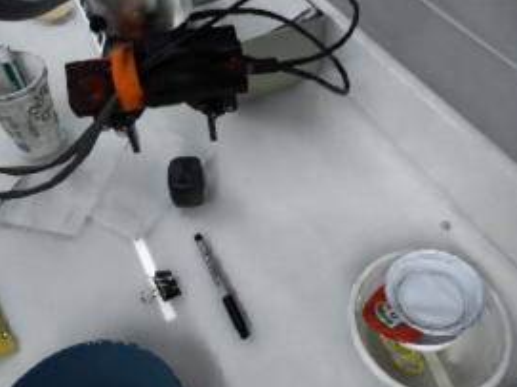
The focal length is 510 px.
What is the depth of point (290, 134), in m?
0.720
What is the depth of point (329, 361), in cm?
51.9
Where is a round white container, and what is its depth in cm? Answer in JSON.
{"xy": [451, 300], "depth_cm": 50.1}
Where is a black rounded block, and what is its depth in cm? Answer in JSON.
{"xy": [182, 172], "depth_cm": 61.0}
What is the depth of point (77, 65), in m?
0.382
